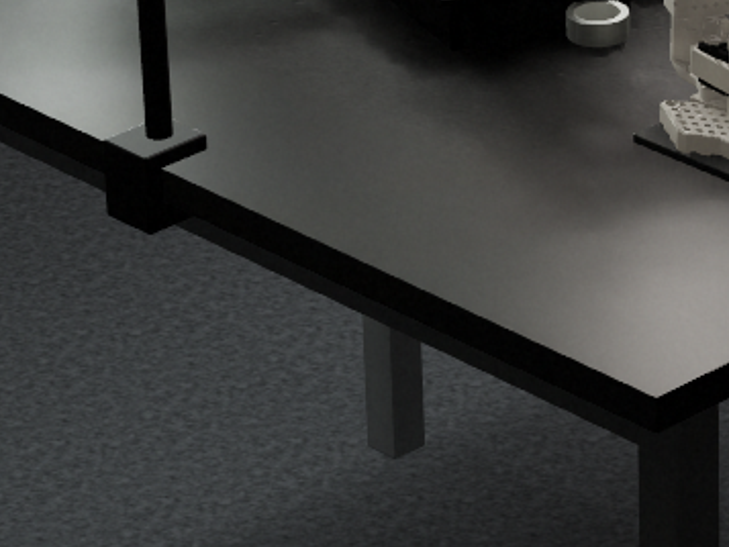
Depth ordering question: point x=184, y=474 in front of the white tape roll at x=587, y=23 relative to the camera? nope
Which is nearer to us in this shot, point x=435, y=256 or point x=366, y=450? Reply in plain English. Of point x=435, y=256 and point x=366, y=450, nearest the camera position is point x=435, y=256.
What's the distance from my viewpoint to point x=560, y=335? Reply in plain English. As far as I can tell, point x=560, y=335 is 3.36 metres from the camera.
What depth would a depth sensor at the camera report for point x=168, y=370? Reply in plain English. Point x=168, y=370 is at a depth of 4.89 metres.
Which is farther from the spot the photo was taken from, point x=640, y=229 or point x=270, y=321? Reply in plain English. Comparing point x=270, y=321 and point x=640, y=229, the more distant object is point x=270, y=321.
Point x=184, y=474 from point x=640, y=229, distance? Reply in plain English. The real-world distance between point x=184, y=474 and point x=640, y=229 is approximately 1.28 metres.
